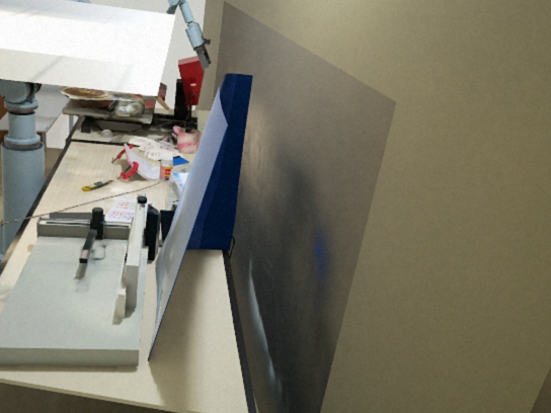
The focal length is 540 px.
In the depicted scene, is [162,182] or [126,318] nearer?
[126,318]

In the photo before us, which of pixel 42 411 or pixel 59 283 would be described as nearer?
pixel 59 283

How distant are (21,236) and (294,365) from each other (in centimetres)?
100.4

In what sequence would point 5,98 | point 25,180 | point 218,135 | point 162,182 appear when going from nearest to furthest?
point 218,135
point 5,98
point 25,180
point 162,182

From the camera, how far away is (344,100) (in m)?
1.47

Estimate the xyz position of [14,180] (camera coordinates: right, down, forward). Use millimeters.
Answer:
(-1054, -104, 2151)

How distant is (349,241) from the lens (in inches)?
55.38

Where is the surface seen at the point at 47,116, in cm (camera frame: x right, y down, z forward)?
(-137.0, -53.8, 319.4)

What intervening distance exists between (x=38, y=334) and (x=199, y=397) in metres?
0.41

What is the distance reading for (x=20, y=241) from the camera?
1749 millimetres

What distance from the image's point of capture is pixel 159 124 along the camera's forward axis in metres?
2.93

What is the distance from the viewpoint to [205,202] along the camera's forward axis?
5.942ft

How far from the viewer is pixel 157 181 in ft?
7.79

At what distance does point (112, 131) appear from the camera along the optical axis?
2846 mm

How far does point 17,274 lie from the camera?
1.58 metres

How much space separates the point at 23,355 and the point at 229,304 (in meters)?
0.58

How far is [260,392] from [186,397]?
99.2cm
